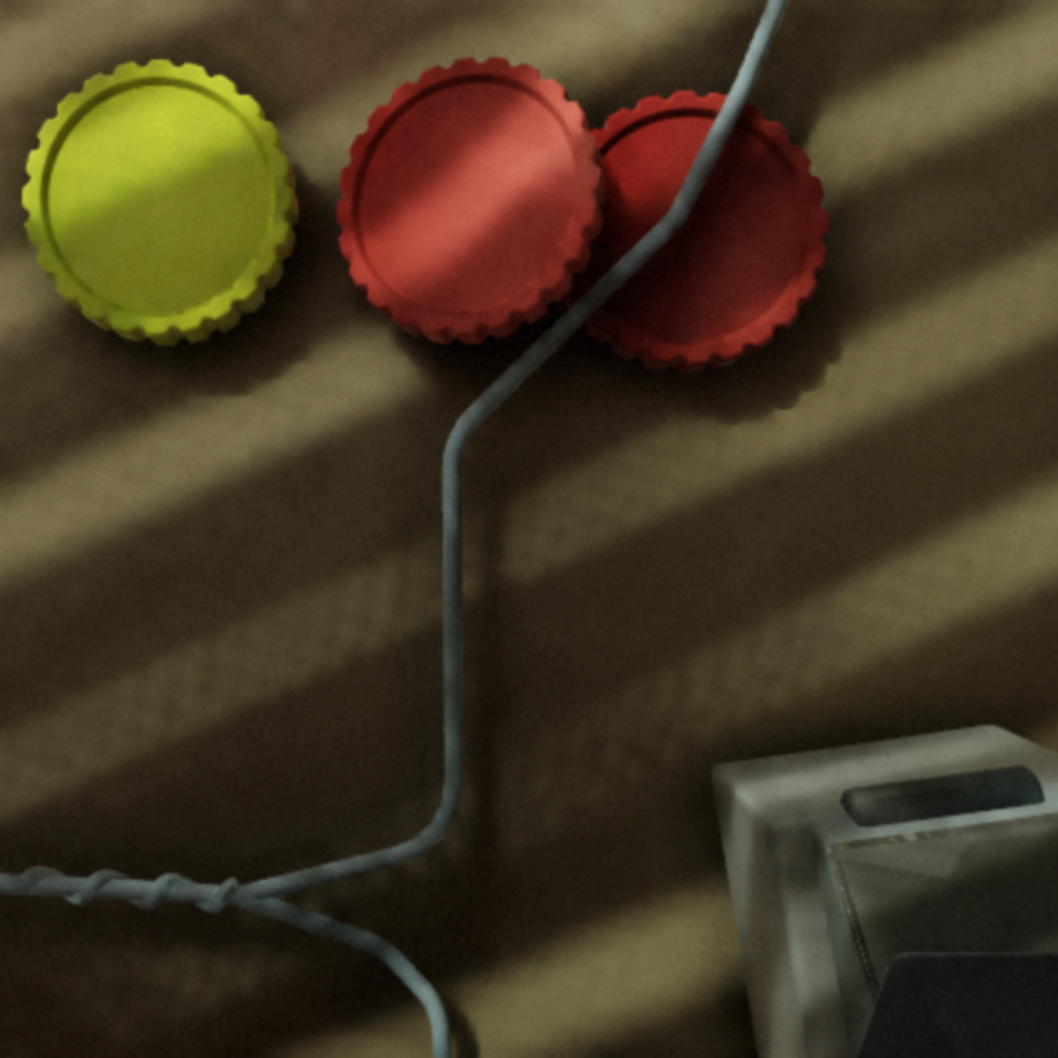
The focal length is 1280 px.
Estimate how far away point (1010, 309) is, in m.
0.162
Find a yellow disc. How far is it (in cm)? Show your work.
Location: (120, 197)
Endpoints: (56, 116), (270, 288)
Size in pixels = √((270 - 56)² + (288 - 116)²) = 275 px
Actual size ≈ 3.2 cm
Depth = focal length × actual size / size in pixels = 1280 × 3.2 / 275 = 14.9 cm
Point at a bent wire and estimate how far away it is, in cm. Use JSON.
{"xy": [664, 232], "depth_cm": 15.2}
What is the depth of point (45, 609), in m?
0.160
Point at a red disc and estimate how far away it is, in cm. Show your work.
Location: (474, 236)
Endpoints: (370, 301), (570, 101)
Size in pixels = √((570 - 370)² + (301 - 101)²) = 283 px
Actual size ≈ 3.3 cm
Depth = focal length × actual size / size in pixels = 1280 × 3.3 / 283 = 14.9 cm
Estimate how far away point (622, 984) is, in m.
0.159
